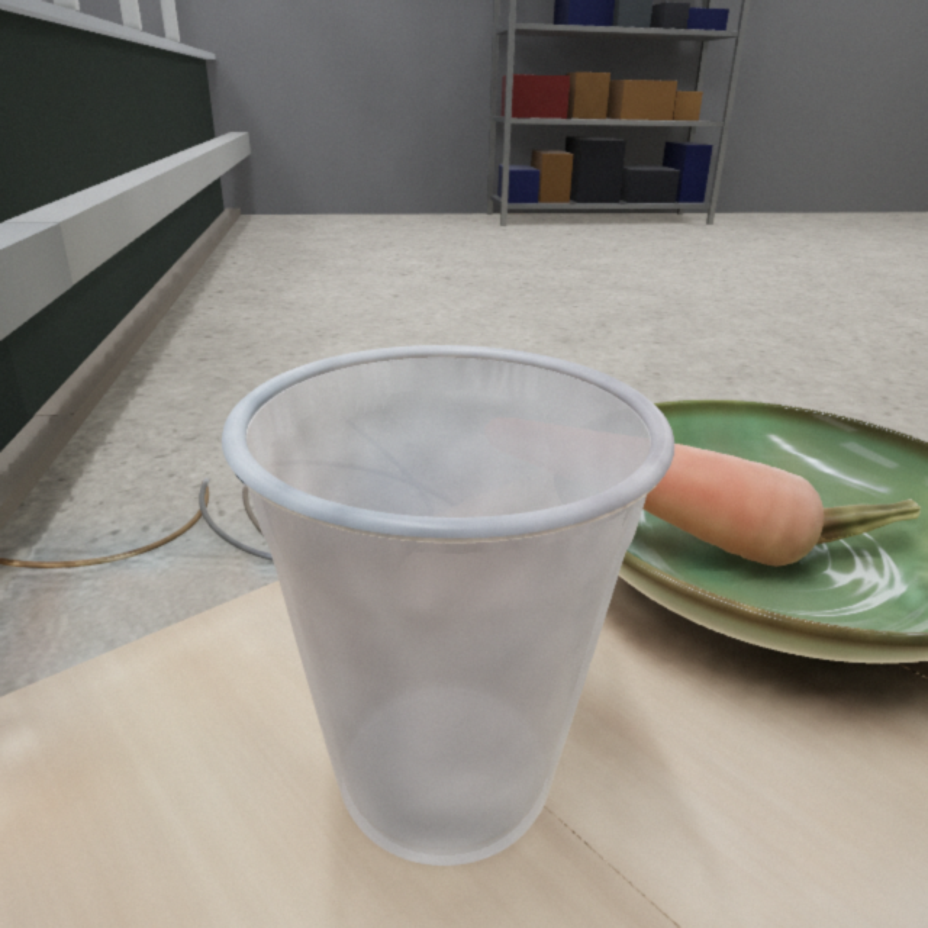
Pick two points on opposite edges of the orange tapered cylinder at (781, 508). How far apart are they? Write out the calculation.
Actual size ≈ 4.0 cm
Edges: (768, 565), (790, 472)
Size in pixels = √((790 − 768)² + (565 − 472)²) = 96 px
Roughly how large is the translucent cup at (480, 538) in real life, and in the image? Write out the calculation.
Actual size ≈ 12.2 cm
Edges: (414, 345), (558, 763)
Size in pixels = √((558 − 414)² + (763 − 345)²) = 442 px
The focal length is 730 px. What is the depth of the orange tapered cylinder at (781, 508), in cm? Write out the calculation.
Depth = focal length × actual size ÷ size in pixels = 730 × 4.0 ÷ 96 = 30.4 cm
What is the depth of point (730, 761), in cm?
23.3
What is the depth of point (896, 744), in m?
0.24
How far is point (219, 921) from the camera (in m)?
0.18
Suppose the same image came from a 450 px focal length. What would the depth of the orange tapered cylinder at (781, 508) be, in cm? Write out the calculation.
Depth = focal length × actual size ÷ size in pixels = 450 × 4.0 ÷ 96 = 18.8 cm
